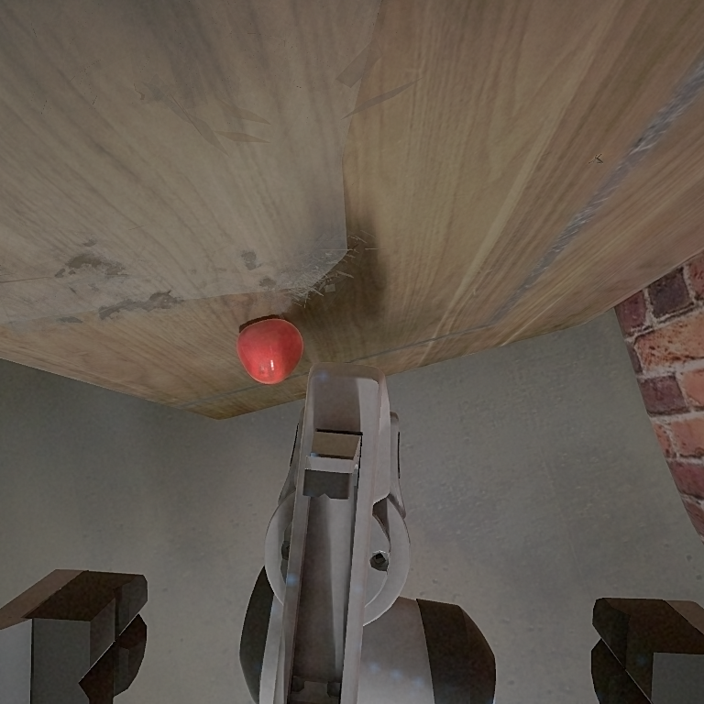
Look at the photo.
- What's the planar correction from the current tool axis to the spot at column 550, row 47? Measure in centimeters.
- right: 7.6cm, then up: 17.3cm
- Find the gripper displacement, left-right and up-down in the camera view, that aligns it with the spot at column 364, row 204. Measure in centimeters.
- left: 0.4cm, then up: 13.1cm
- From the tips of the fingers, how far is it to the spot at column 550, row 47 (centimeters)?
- 22.9cm
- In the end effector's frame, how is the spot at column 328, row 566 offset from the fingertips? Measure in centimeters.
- left: 1.9cm, then down: 5.5cm, then forward: 13.8cm
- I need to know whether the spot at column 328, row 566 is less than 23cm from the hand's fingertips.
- yes
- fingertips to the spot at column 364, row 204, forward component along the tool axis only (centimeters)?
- 21.1cm
